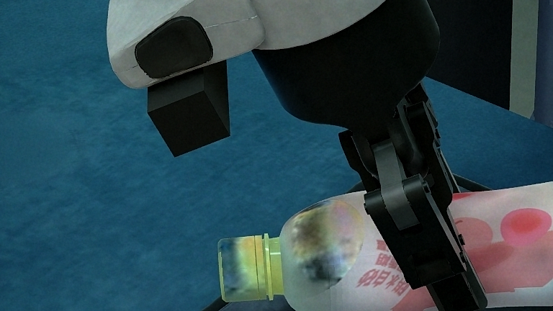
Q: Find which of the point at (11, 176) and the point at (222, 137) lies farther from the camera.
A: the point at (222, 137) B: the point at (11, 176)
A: B: the point at (11, 176)
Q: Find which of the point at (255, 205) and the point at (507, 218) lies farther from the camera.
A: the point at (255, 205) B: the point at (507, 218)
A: A: the point at (255, 205)
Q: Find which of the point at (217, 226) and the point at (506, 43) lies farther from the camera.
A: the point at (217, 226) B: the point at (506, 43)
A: B: the point at (506, 43)
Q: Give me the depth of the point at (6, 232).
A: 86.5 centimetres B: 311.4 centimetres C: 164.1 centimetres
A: A: 86.5 centimetres
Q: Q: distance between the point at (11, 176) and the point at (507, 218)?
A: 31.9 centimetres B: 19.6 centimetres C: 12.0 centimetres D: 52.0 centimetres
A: A: 31.9 centimetres
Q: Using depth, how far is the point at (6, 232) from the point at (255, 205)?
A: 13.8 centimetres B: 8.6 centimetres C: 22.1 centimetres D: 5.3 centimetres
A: A: 13.8 centimetres
